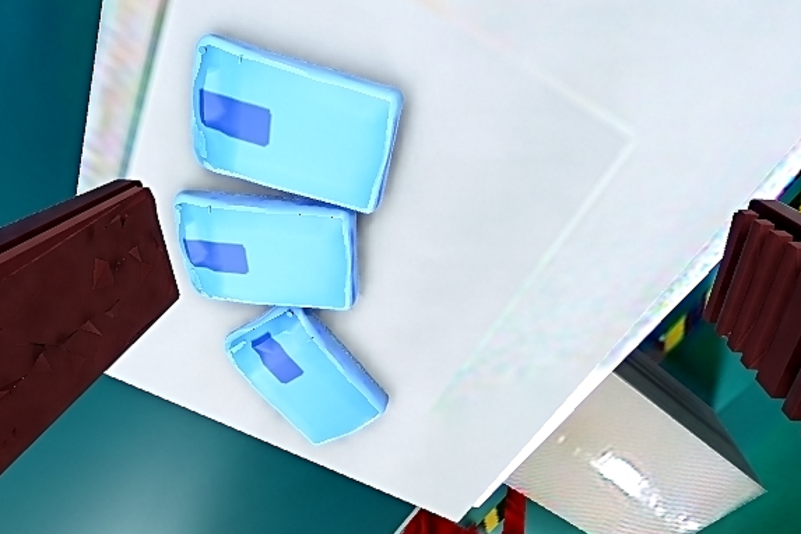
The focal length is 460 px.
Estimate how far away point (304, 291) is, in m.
0.26
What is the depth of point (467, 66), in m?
0.22
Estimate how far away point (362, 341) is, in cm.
29.5
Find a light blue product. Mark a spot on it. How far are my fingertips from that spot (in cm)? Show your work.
Where the fingertips would meet: at (441, 253), depth ~ 7.9 cm
Light blue product: at (280, 141), depth ~ 22.3 cm
Forward = object depth - fingertip depth = 22.3 - 7.9 = 14.4 cm
Right of the fingertips ~ -7.8 cm
Down from the fingertips ~ -5.6 cm
Total distance = sqrt(forward**2 + right**2 + down**2) = sqrt(14.4**2 + (-7.8)**2 + (-5.6)**2) = 17.3 cm
